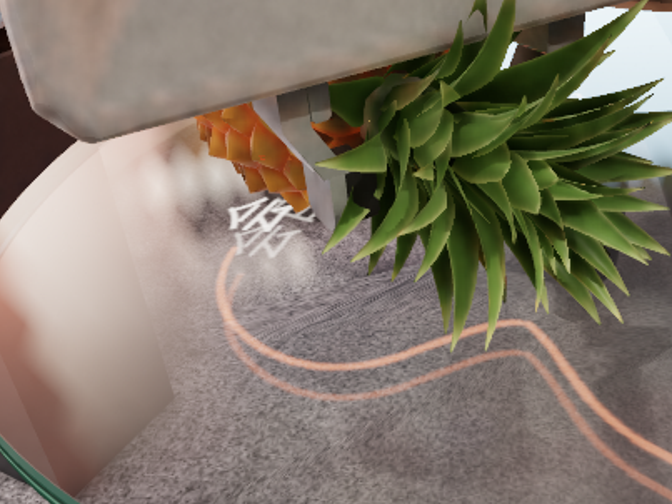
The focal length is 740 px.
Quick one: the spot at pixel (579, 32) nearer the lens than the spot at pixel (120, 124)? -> No.
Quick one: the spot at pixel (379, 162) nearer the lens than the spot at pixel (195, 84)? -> No.
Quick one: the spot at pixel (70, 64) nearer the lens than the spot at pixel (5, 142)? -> Yes.
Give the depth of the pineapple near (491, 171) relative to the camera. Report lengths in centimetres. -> ~17.2 cm.
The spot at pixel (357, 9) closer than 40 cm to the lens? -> Yes.
